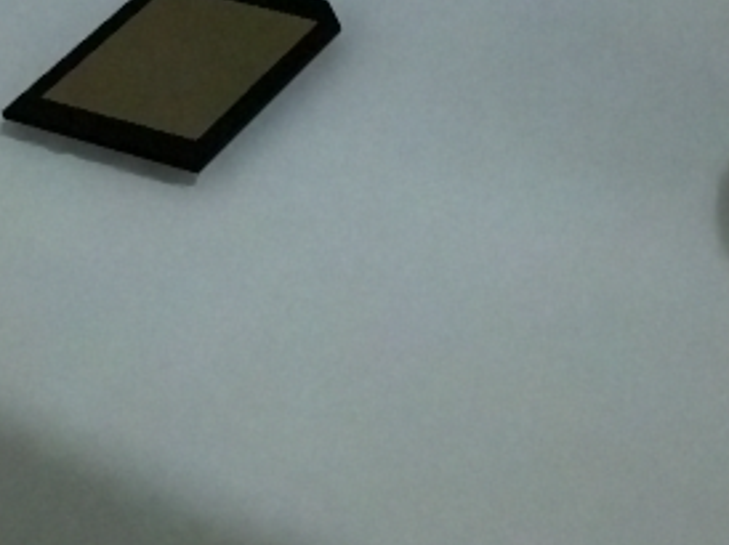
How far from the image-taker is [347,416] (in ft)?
0.692

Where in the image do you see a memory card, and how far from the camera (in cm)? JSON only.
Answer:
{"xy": [200, 25], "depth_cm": 25.7}

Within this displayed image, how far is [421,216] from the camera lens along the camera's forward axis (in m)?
0.233

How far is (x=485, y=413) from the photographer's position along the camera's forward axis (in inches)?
8.27

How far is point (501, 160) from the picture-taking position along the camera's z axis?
0.239 m

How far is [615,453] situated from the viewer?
0.674 feet

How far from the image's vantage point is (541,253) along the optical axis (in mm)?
227

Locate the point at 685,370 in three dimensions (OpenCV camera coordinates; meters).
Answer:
(0.028, 0.009, 0.213)

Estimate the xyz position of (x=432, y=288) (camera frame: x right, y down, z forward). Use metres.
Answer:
(0.006, 0.001, 0.224)

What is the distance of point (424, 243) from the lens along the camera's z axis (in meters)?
0.229

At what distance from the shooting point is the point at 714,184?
9.21 inches
